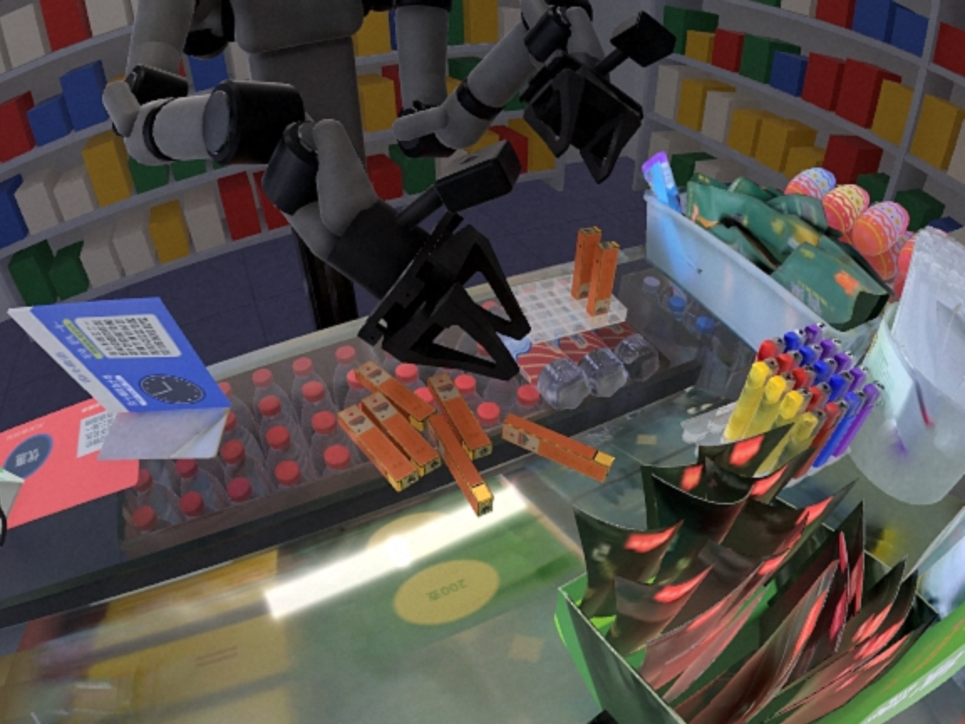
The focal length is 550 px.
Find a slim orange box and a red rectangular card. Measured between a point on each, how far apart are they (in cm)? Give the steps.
Slim orange box: pixel (528, 434), depth: about 37.6 cm
Red rectangular card: pixel (54, 485), depth: about 37.8 cm
Gap in the image plane: about 37.8 cm
Depth gap = 37.8 - 37.6 = 0.2 cm
Total distance = sqrt(gap in the image plane^2 + depth gap^2) = sqrt(37.8^2 + 0.2^2) = 37.8 cm
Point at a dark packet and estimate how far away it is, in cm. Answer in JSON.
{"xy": [640, 617], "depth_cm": 22.3}
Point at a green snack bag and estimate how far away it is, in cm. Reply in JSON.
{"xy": [835, 305], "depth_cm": 35.5}
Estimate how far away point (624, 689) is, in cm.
21.3
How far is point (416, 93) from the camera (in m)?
0.699
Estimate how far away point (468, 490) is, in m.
0.350
